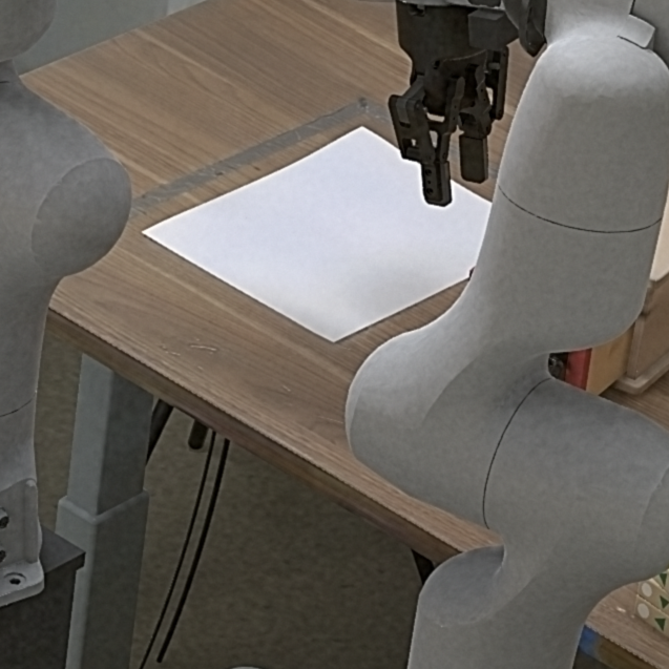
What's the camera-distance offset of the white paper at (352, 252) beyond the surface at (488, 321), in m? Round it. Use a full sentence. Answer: The distance from the camera to the white paper at (352, 252) minus the distance to the surface at (488, 321) comes out to 0.9 m.
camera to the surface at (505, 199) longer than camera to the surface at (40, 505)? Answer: No
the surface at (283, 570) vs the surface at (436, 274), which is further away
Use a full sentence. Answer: Seen from the camera, of the surface at (283, 570) and the surface at (436, 274) the further one is the surface at (283, 570).
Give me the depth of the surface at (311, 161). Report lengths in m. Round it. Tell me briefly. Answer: The surface at (311, 161) is at a depth of 4.3 m.
